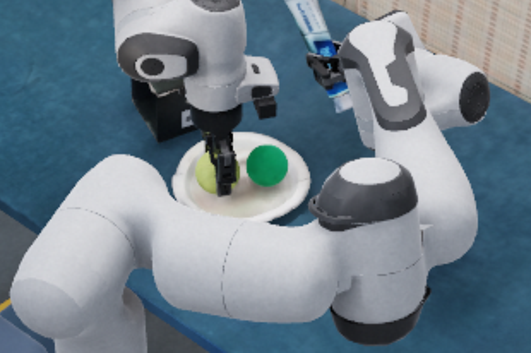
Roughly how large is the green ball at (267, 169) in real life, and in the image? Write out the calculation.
Physical size ≈ 6.3 cm
Edges: (267, 143), (267, 186)
Size in pixels = 186 − 143 = 43 px
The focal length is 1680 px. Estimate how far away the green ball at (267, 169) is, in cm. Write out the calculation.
Depth = focal length × physical size ÷ size in pixels = 1680 × 6.3 ÷ 43 = 246.1 cm
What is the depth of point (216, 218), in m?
1.87
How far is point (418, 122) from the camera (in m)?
2.04
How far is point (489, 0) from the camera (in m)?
2.67
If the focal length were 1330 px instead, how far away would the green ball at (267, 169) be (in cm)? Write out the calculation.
Depth = focal length × physical size ÷ size in pixels = 1330 × 6.3 ÷ 43 = 194.9 cm
